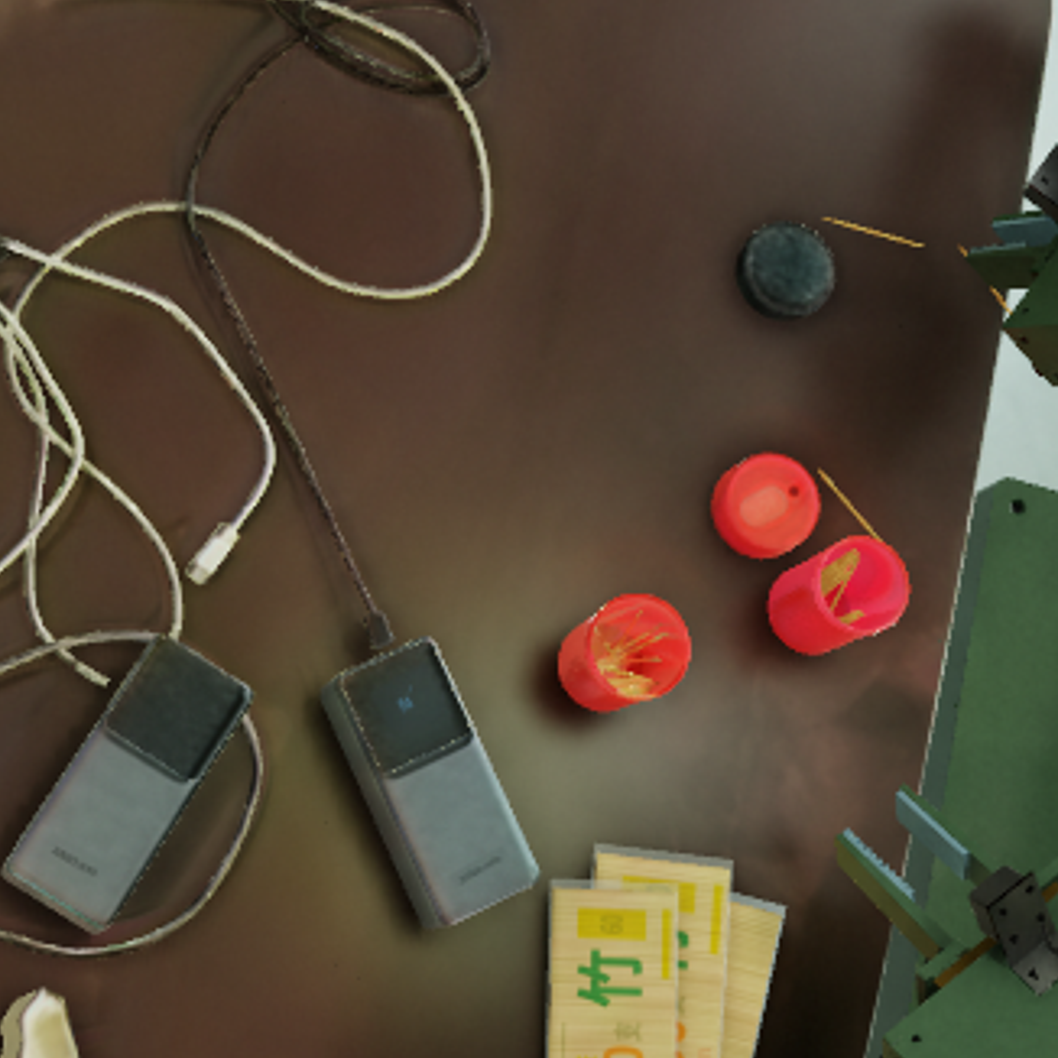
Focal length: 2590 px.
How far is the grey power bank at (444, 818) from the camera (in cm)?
119.5
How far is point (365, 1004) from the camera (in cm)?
122.0
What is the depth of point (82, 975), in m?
1.19
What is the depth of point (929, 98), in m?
1.42
